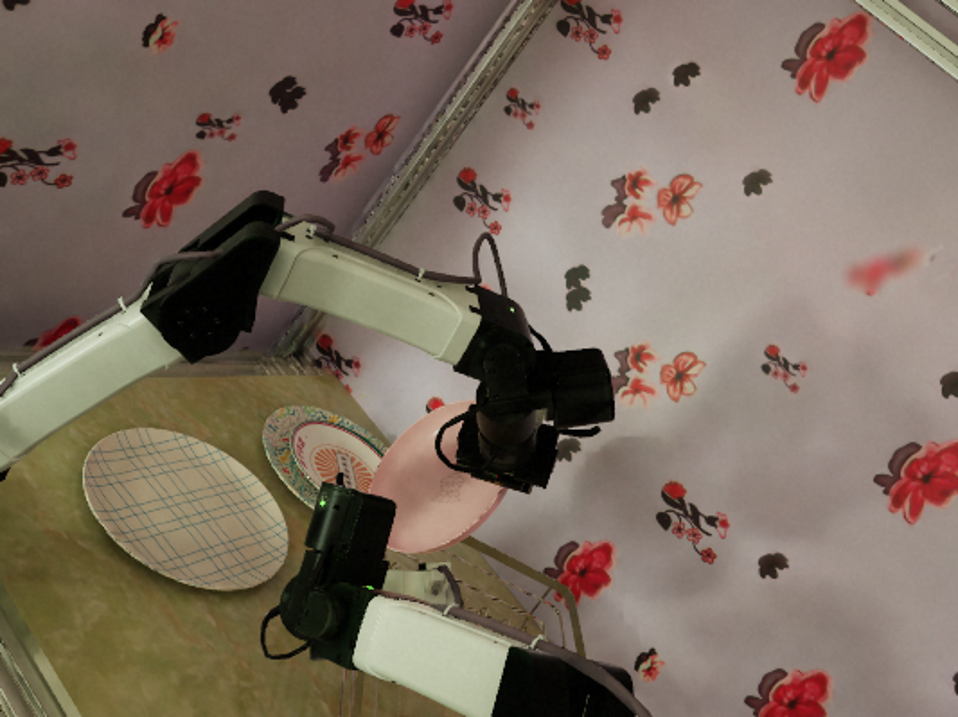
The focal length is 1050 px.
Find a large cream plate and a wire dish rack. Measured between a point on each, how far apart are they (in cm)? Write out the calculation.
Large cream plate: pixel (166, 500), depth ~ 120.4 cm
Wire dish rack: pixel (482, 547), depth ~ 136.1 cm
Offset in the image plane ~ 35.8 cm
Depth offset = 136.1 - 120.4 = 15.7 cm
Straight-line distance = sqrt(offset in the image plane**2 + depth offset**2) = sqrt(35.8**2 + 15.7**2) = 39.1 cm
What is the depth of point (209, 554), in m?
1.182
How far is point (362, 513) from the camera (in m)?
0.842
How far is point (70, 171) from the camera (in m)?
1.199
